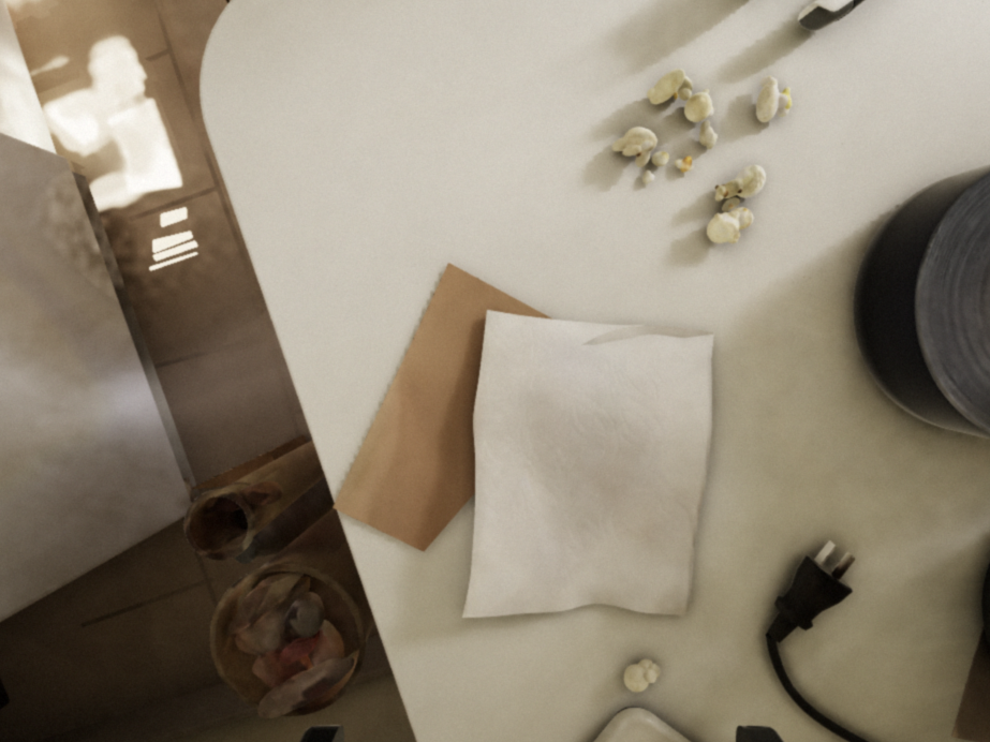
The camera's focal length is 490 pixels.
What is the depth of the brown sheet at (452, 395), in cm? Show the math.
Physical size ≈ 16.4 cm
Opposite edges: (387, 534), (502, 291)
Size in pixels = √((502 - 387)² + (534 - 291)²) = 269 px
Distance from the camera = focal length × physical size / size in pixels = 490 × 16.4 / 269 = 29.9 cm
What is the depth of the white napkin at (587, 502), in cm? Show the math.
Physical size ≈ 17.1 cm
Opposite edges: (582, 605), (597, 323)
Size in pixels = √((597 - 582)² + (605 - 323)²) = 282 px
Distance from the camera = focal length × physical size / size in pixels = 490 × 17.1 / 282 = 29.7 cm
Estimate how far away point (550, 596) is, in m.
0.294
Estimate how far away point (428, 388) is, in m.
0.298
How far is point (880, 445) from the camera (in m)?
0.298
